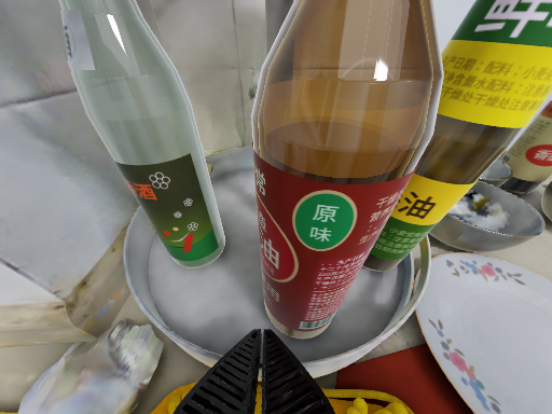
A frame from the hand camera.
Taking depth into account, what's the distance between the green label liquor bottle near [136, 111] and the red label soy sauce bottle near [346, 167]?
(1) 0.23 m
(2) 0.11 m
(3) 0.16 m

2

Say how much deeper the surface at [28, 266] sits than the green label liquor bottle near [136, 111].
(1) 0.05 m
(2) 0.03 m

2

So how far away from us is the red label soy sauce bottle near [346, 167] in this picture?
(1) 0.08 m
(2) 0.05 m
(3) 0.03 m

2

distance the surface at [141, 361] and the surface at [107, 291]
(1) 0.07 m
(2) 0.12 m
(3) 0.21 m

1

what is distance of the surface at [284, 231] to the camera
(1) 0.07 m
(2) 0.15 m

1

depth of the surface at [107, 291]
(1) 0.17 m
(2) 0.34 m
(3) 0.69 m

1

